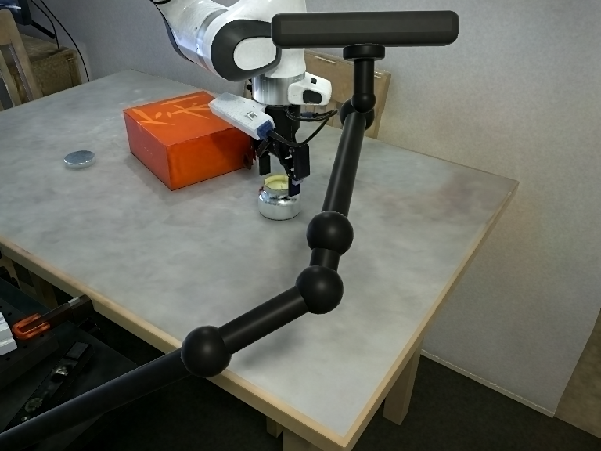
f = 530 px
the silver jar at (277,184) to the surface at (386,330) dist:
14.6 inches
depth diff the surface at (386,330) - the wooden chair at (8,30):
-36.2 inches
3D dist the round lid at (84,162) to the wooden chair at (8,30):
34.4 inches
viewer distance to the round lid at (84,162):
44.4 inches
